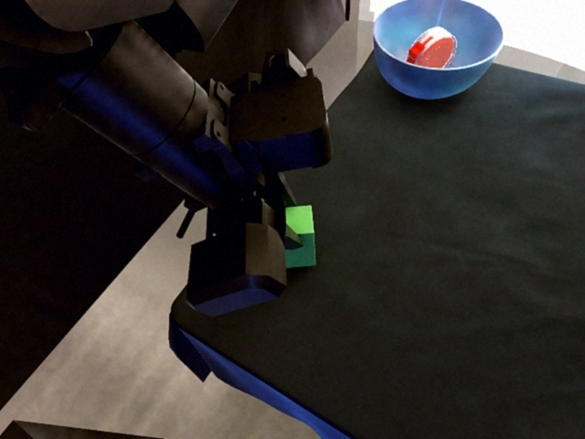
Input: I need the depth offset of pixel x=512, y=214 relative to pixel x=87, y=16, please. In m, please. Just the number.
Output: 0.253
Input: How far is pixel x=313, y=315 located from pixel x=93, y=30, in m? Just the number.
Output: 0.273
Input: Can you tell me which is farther away, pixel x=160, y=103 or pixel x=273, y=245?
Output: pixel x=273, y=245
Input: What distance is pixel x=350, y=114 from the camera at, in m? Just the number.
Output: 0.483
Input: camera to pixel x=93, y=30 distance pls
In m, please. Just the number.
Output: 0.151
Input: How far away does pixel x=313, y=315 sit from the point where this was shot, in m? Just the number.
Output: 0.347
